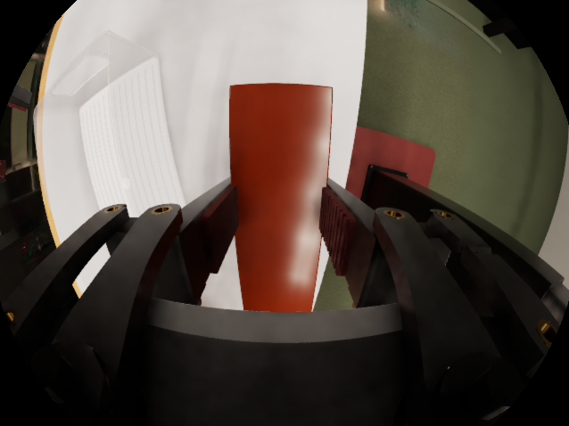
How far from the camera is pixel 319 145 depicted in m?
0.089

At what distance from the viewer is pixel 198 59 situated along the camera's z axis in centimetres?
14.1

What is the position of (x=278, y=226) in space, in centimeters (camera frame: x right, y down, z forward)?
(-0.3, 0.7, 10.4)

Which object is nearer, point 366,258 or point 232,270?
point 366,258

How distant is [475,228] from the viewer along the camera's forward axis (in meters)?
0.253

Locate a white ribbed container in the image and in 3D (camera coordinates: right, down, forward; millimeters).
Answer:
(125,132), at (-110, -56, 104)

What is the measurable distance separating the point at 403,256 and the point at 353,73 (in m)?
0.179

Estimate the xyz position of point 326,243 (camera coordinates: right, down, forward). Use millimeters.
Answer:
(18, 13, 85)

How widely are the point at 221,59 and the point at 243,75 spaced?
0.029m

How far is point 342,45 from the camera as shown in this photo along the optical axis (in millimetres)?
134

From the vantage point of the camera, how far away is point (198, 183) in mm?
186

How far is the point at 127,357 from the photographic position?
0.47 inches

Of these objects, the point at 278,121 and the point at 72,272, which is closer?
the point at 72,272

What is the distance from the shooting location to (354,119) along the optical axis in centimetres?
16.0

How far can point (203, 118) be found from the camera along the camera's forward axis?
16.4cm

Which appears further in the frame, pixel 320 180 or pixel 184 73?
pixel 184 73

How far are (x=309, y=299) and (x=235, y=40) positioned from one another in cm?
22.1

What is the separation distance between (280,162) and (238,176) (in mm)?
21
